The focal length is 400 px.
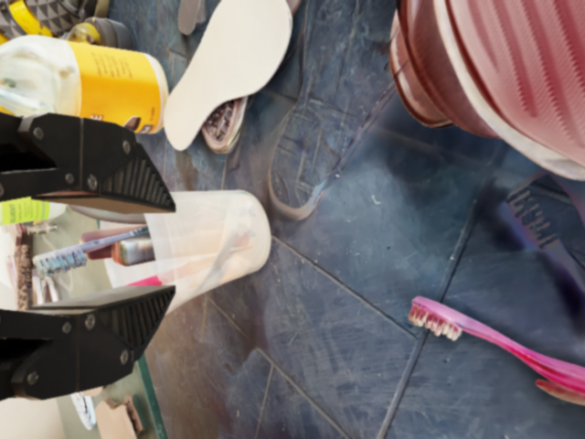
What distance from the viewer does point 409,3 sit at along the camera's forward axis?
198mm

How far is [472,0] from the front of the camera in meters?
0.165

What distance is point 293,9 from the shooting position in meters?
0.312

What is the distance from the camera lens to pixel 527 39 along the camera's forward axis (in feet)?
0.502

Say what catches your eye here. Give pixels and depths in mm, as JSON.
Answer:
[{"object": "purple toothbrush", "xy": [52, 258], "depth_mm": 289}, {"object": "cream insole", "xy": [237, 37], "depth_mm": 354}, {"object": "pink toothbrush", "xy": [437, 319], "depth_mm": 247}]

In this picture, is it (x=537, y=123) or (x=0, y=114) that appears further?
(x=537, y=123)

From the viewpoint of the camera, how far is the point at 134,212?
0.655ft

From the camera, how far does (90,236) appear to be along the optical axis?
1.071ft

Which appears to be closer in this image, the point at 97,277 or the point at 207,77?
the point at 207,77

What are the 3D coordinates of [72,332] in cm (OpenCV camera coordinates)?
(-6.6, 3.4, 12.4)

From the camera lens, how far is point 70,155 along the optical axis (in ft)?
0.410

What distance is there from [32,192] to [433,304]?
0.733 feet

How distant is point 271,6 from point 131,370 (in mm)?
278

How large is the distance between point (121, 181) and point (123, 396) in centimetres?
76.5

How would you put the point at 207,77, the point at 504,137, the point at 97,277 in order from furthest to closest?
the point at 97,277 → the point at 207,77 → the point at 504,137

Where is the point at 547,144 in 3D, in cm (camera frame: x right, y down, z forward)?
(10.3, -3.0, 15.4)

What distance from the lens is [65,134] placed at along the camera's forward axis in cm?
12.3

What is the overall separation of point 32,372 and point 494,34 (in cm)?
19.9
